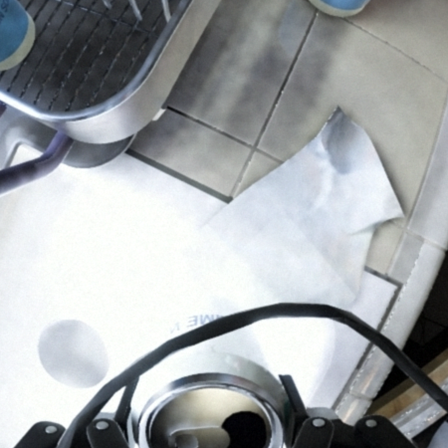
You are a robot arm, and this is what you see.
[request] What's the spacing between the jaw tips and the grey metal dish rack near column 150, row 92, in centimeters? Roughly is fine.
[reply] roughly 16 centimeters
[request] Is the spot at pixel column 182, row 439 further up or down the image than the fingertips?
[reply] down
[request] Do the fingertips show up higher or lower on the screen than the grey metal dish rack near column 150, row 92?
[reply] lower
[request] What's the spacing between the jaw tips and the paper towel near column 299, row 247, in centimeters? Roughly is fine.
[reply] roughly 15 centimeters
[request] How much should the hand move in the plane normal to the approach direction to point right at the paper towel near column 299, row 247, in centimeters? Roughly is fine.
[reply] 7 centimeters right, 5 centimeters up
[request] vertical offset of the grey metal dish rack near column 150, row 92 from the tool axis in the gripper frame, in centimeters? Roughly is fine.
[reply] 15 centimeters up
